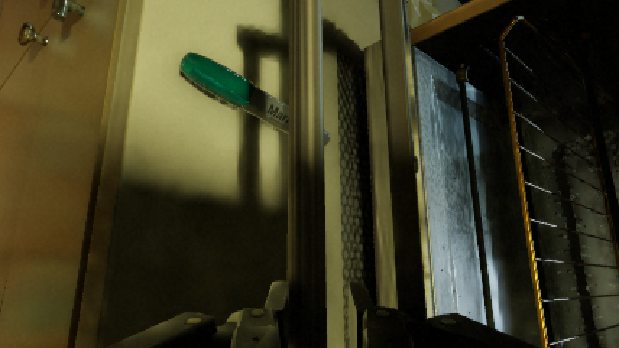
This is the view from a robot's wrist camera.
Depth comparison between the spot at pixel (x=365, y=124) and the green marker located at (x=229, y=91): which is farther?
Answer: the spot at pixel (x=365, y=124)
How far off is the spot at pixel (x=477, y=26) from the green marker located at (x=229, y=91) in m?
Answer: approx. 0.214 metres
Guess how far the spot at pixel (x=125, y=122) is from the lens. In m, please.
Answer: approx. 0.261 metres
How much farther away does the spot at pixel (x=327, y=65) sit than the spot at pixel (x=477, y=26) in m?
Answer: approx. 0.054 metres
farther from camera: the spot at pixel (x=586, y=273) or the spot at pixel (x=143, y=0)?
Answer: the spot at pixel (x=586, y=273)
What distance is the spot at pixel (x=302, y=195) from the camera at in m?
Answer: approx. 0.178 metres
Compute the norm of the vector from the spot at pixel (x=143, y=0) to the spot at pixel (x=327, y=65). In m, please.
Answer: approx. 0.178 metres
